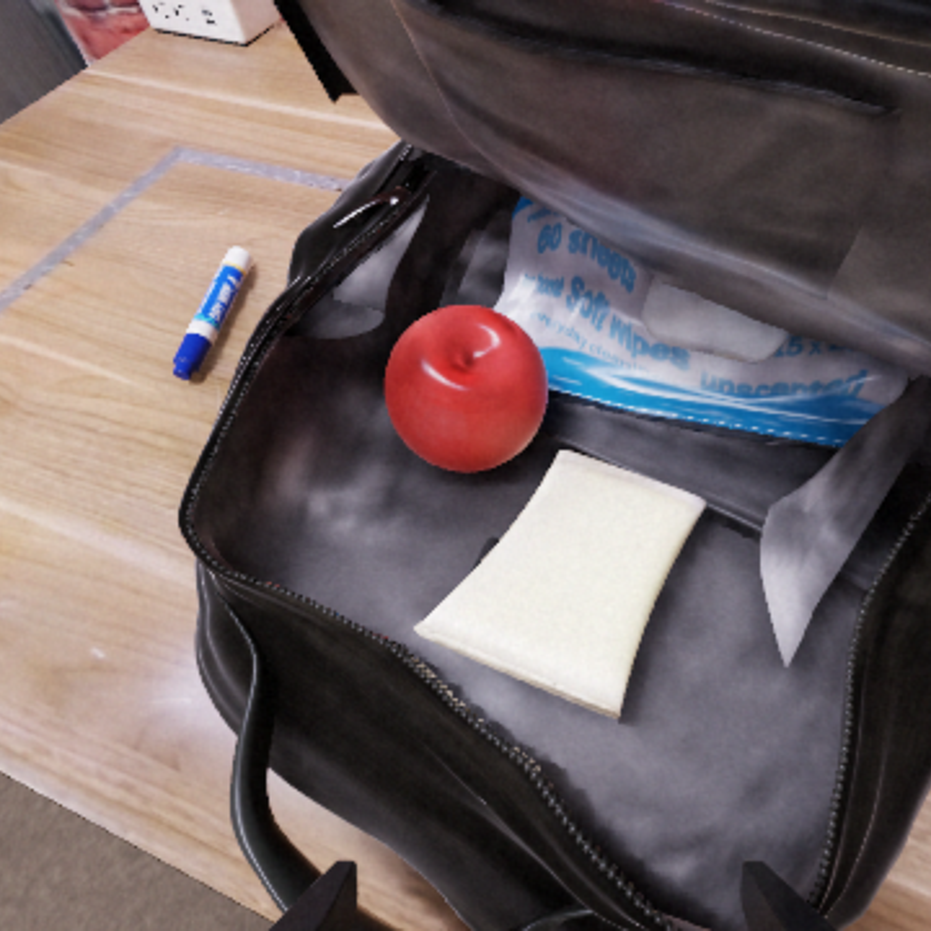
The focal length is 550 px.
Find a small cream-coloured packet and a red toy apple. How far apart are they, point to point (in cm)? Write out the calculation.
Small cream-coloured packet: pixel (601, 523), depth ~ 23.3 cm
Red toy apple: pixel (471, 384), depth ~ 23.0 cm
Gap across the image ~ 8.0 cm
Depth gap = 23.3 - 23.0 = 0.3 cm
Total distance = sqrt(gap across the image**2 + depth gap**2) = sqrt(8.0**2 + 0.3**2) = 8.0 cm
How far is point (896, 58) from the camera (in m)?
0.082
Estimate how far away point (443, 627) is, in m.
0.202
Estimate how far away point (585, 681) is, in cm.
19.1
